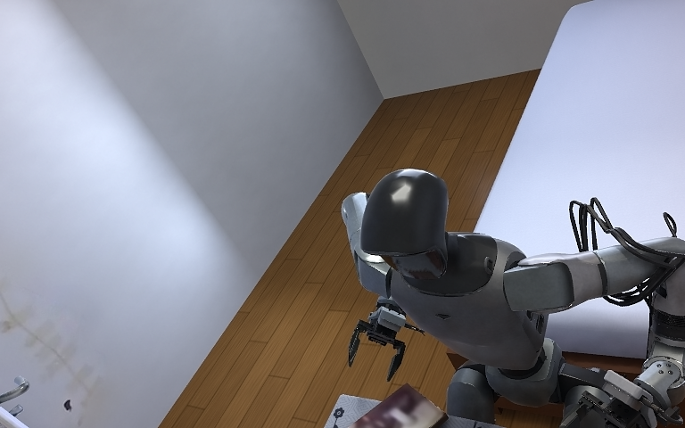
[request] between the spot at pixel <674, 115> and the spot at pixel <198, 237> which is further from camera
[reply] spot at pixel <198, 237>
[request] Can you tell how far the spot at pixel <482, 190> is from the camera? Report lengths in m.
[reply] 2.83
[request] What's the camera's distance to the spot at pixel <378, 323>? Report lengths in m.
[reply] 1.14
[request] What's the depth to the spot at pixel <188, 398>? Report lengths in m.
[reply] 2.63
